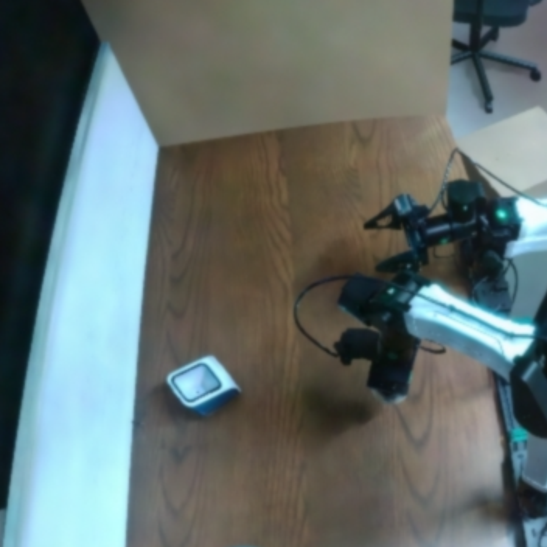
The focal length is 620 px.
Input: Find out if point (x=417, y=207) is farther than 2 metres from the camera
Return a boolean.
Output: False
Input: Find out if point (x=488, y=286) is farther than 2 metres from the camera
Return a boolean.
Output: False
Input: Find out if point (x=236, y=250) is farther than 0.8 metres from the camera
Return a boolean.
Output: True
